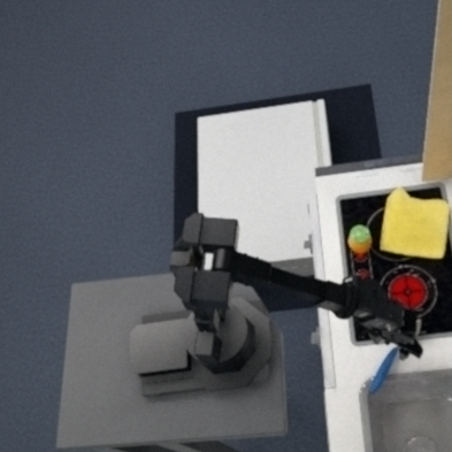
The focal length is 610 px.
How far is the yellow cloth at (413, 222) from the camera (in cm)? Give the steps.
True span ≈ 11.1 cm
Edge pixels: (384, 218), (447, 227)
Apparent span = √((447 - 384)² + (227 - 218)²) = 64 px
Distance from the camera = focal length × true span / apparent span = 610 × 11.1 / 64 = 105.8 cm
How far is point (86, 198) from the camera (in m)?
2.181
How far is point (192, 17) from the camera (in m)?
2.445
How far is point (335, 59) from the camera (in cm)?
226.2
